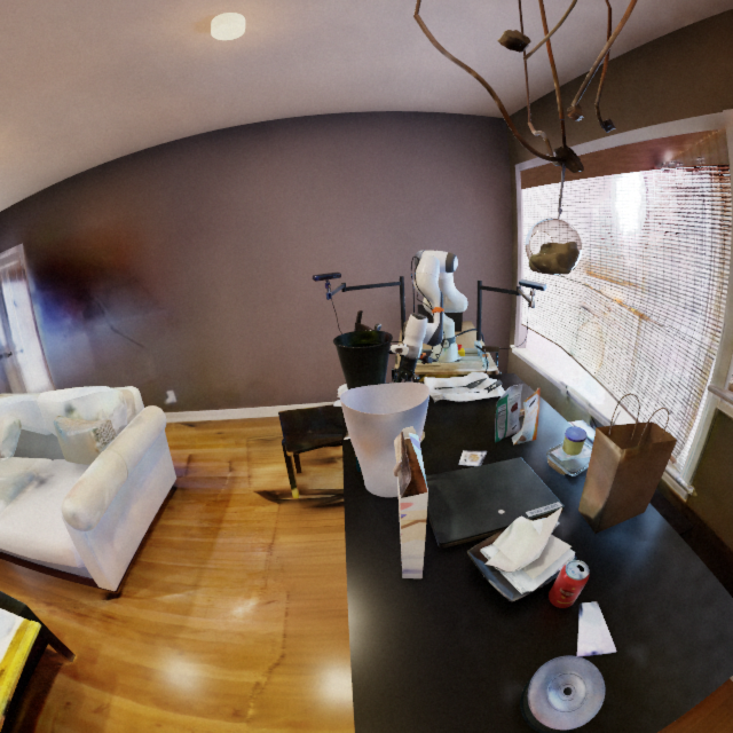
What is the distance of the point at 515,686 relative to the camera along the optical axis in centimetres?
46.6

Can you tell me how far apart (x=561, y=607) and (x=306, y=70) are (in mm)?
2529

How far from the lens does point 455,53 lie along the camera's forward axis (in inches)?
54.44

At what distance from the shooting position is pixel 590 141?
1518 mm

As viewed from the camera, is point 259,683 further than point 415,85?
No

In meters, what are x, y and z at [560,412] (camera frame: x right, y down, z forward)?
(1.387, 0.331, 2.335)

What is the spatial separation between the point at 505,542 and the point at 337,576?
1.121m

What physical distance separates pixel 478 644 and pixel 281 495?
5.941ft

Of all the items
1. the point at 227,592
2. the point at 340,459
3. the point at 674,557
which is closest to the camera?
the point at 674,557

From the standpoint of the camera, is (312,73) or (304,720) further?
(312,73)

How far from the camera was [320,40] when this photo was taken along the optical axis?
123.6 centimetres

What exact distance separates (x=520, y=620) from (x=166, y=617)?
62.60 inches

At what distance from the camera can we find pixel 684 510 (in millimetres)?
1133

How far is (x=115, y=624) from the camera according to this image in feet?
3.800

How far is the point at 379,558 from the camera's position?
2.766ft

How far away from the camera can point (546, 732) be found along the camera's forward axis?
1.157ft

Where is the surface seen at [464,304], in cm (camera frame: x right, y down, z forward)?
(53.4, -34.1, 191.9)
